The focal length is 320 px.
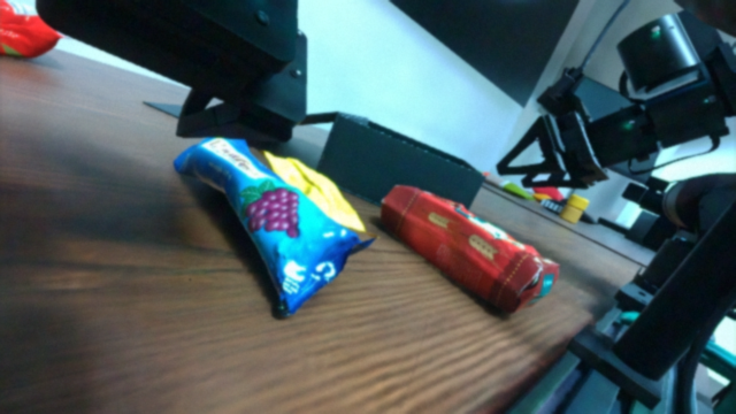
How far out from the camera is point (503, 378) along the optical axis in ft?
0.560

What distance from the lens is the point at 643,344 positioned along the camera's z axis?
0.560 ft

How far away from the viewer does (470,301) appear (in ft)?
0.793

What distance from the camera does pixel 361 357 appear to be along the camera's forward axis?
0.478 feet

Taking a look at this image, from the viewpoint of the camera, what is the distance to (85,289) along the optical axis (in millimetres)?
123

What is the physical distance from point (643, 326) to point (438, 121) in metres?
1.190

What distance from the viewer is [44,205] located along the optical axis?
158 millimetres

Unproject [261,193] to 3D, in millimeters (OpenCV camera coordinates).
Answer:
(-59, -7, 179)

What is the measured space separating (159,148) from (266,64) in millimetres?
249

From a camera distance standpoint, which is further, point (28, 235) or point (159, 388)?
point (28, 235)

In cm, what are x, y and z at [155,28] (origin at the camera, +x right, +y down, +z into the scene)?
(-5.1, -4.3, 7.8)

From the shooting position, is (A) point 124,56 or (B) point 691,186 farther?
(B) point 691,186

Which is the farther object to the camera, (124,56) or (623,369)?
(623,369)

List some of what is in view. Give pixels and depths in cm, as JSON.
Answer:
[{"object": "blue wafer pack", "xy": [303, 230], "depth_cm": 15.6}, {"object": "red biscuit packet", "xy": [481, 258], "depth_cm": 24.2}]

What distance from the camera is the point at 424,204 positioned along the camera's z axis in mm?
284

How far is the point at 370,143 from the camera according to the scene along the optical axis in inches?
14.62

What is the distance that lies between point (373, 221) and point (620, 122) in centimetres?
29.1

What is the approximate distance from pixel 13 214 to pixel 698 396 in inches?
17.28
